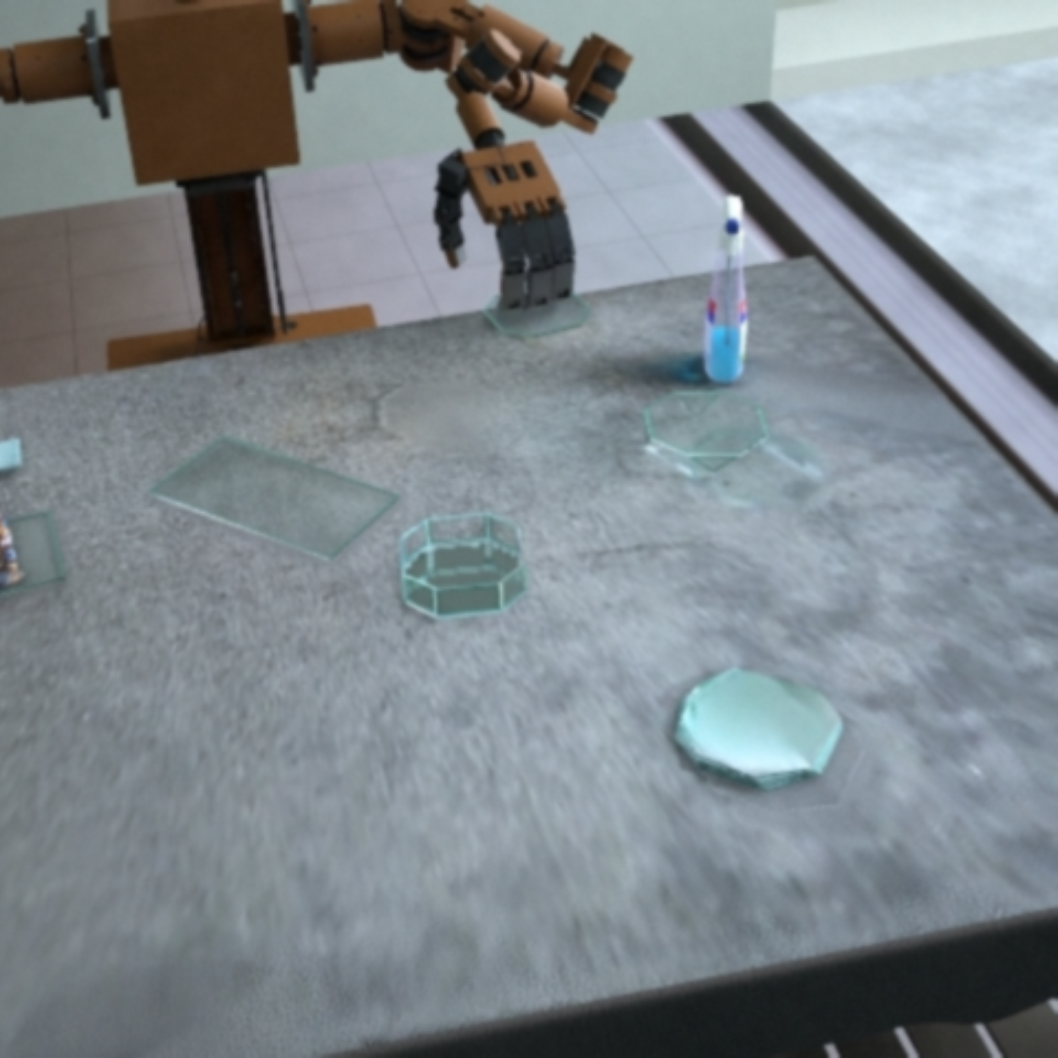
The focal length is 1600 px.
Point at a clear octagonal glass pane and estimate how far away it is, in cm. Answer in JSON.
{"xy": [567, 318], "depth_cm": 239.0}
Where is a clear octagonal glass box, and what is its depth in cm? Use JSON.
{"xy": [494, 576], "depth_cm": 190.0}
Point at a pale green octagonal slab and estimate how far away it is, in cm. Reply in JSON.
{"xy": [743, 702], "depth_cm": 167.5}
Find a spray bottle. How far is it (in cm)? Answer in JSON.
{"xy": [719, 355], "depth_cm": 218.1}
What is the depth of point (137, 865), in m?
1.581
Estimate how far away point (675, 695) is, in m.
1.712
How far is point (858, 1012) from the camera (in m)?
1.463
